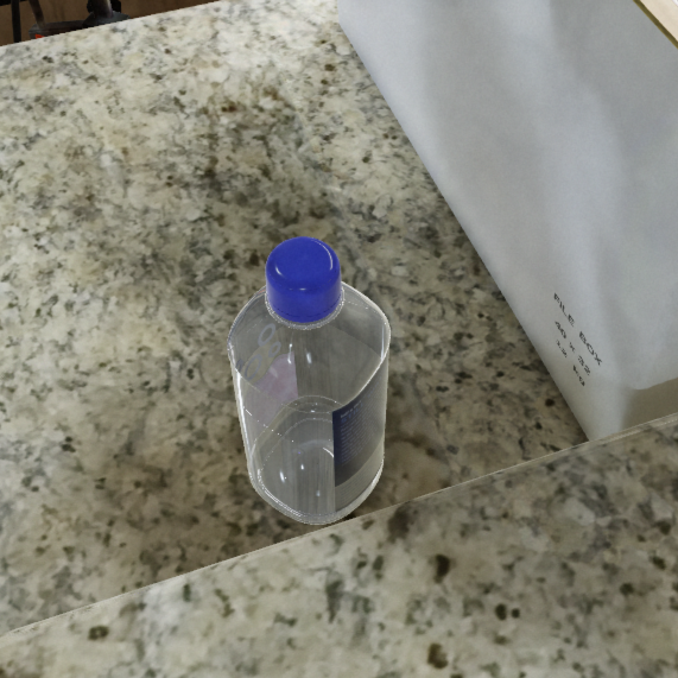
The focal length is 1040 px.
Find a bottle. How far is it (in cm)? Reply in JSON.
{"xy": [315, 369], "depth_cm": 43.0}
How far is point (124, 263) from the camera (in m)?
0.631
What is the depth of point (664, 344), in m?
0.462
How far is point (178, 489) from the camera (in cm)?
55.0
